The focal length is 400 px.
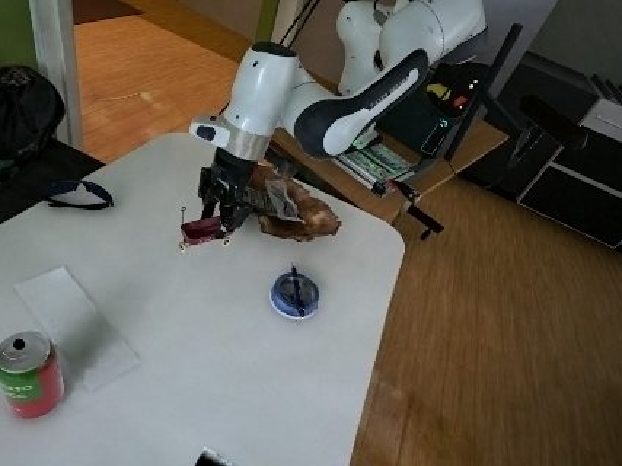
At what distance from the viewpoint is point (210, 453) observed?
0.569m

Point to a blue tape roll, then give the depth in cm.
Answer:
[280, 302], 77.5 cm

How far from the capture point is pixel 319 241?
994 mm

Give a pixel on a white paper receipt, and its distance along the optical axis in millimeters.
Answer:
(91,332), 647 millimeters

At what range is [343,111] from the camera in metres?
0.605

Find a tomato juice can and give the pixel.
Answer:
[40, 376]

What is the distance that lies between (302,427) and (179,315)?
0.288 m

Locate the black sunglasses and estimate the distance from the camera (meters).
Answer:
[99, 192], 0.872 meters

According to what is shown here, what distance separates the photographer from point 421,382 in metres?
1.677

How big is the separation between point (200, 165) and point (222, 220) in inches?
16.21

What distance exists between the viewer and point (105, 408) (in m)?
0.573

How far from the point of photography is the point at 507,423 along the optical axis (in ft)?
5.425

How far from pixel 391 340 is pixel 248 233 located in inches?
43.28

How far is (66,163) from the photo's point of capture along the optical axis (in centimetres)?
124.5

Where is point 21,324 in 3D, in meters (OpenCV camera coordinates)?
(-0.458, 0.144, 0.626)

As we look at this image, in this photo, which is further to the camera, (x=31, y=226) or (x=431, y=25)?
(x=31, y=226)

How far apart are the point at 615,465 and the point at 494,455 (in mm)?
573

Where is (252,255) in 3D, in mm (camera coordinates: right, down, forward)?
(-130, 50, 888)

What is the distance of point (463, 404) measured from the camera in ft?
5.442

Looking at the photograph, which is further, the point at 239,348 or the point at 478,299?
the point at 478,299

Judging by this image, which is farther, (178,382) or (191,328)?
(191,328)
